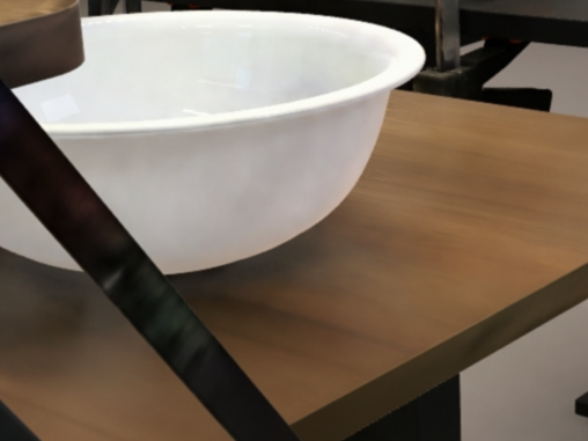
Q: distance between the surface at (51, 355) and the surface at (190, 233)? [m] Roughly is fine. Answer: 0.06 metres.
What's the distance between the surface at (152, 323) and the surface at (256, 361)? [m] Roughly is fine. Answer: 0.10 metres.
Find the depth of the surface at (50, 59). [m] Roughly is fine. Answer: 0.33 metres.
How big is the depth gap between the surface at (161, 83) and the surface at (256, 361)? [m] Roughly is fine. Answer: 0.19 metres.
